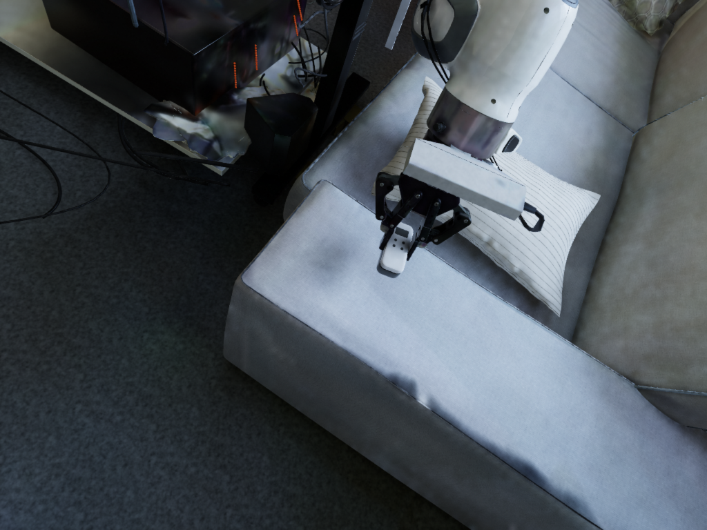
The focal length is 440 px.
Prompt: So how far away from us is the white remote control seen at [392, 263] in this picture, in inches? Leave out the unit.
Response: 23.6

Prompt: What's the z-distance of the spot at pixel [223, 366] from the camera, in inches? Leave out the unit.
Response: 40.1

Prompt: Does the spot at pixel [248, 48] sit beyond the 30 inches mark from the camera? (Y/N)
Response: Y.

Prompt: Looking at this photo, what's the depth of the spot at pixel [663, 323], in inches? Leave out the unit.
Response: 28.3

